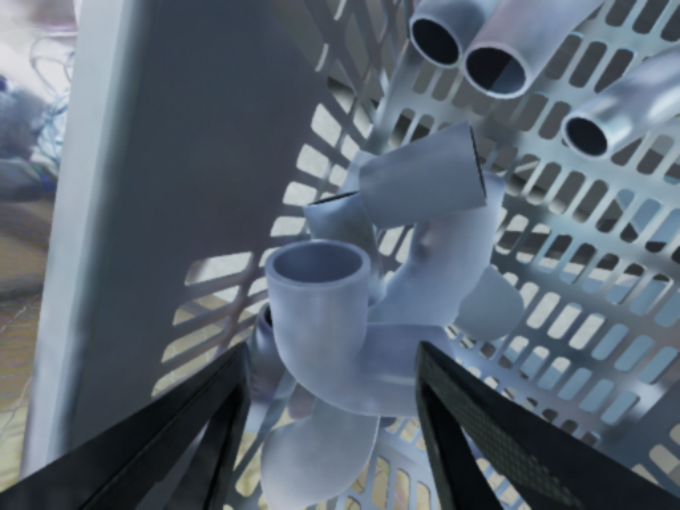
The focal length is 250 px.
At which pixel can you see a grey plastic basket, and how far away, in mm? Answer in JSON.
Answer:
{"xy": [146, 106], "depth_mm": 58}

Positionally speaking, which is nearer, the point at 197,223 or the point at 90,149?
the point at 90,149

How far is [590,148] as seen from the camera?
0.160m

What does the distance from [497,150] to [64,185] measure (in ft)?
0.726

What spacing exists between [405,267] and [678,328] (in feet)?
0.608

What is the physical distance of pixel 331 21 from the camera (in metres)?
0.098

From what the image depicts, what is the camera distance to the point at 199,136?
7.3 cm

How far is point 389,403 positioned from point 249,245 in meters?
0.100

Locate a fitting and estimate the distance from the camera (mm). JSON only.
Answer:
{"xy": [413, 181], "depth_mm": 118}

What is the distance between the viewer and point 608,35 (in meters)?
0.155

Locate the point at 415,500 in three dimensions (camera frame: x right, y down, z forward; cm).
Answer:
(6.0, 19.6, 20.2)

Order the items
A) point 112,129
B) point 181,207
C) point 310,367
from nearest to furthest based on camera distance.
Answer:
1. point 112,129
2. point 181,207
3. point 310,367

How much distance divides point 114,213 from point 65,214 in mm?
10

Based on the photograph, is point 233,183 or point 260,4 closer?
point 260,4

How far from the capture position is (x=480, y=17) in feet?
0.473

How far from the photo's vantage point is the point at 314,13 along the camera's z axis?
8.9cm

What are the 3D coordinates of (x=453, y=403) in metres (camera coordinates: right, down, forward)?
(0.030, 0.039, 0.066)

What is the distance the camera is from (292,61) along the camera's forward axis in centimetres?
9.0

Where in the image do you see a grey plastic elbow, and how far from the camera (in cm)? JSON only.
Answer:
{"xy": [338, 328], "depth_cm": 10.4}

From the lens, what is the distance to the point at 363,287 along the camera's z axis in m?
0.105
